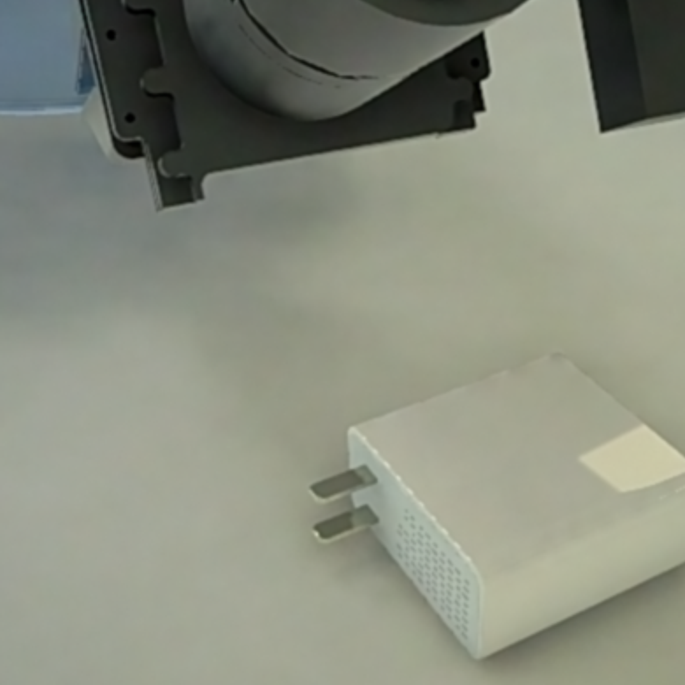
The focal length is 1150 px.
What distance separates the white charger near (587,515) from the camera?
1: 36cm
2: 55cm
3: 83cm
4: 24cm
4
What distance separates the spot at (85,582) from the camera?
1: 27cm
2: 14cm
3: 53cm
4: 102cm
1
What distance separates the spot at (374,652) from the camera?
1: 16cm
2: 25cm
2
What distance separates the spot at (139,199) from the camera?
1: 43cm
2: 30cm
1
